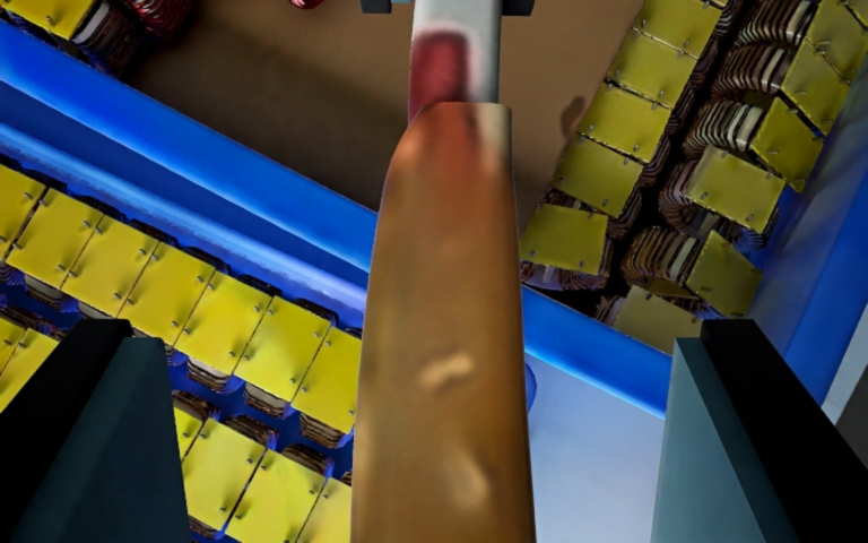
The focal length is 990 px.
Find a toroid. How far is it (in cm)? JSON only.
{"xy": [96, 298], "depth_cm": 27.6}
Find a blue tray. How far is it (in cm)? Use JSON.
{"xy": [310, 207], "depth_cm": 24.1}
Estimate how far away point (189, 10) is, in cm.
28.0
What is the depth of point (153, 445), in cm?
7.6
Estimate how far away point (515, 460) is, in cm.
12.0
